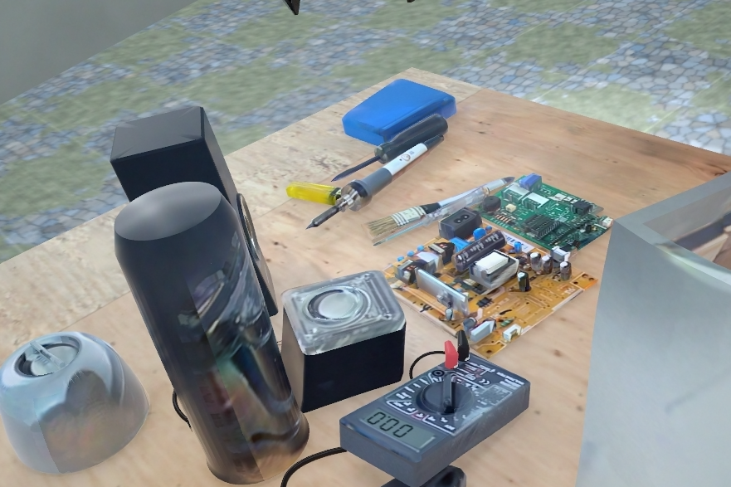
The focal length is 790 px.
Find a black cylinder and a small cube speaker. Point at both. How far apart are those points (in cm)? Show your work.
Black cylinder: pixel (207, 362), depth ≈ 46.6 cm
Small cube speaker: pixel (330, 328), depth ≈ 55.4 cm
Difference across the image ≈ 6.3 cm
Depth difference = 55.4 - 46.6 = 8.8 cm
Total distance = √(difference across the image² + depth difference²) = √(6.3² + 8.8²) = 10.8 cm
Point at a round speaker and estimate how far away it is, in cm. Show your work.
Location: (69, 386)
Edges: (38, 336), (101, 462)
Size in pixels = √((101 - 38)² + (462 - 336)²) = 141 px
True size ≈ 10.4 cm
Distance from the camera = focal length · true size / size in pixels = 790 · 10.4 / 141 = 58.3 cm
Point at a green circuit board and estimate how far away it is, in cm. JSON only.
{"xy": [575, 216], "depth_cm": 73.2}
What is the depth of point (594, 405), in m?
0.39
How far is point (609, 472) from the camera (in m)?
0.40
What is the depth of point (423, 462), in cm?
47.1
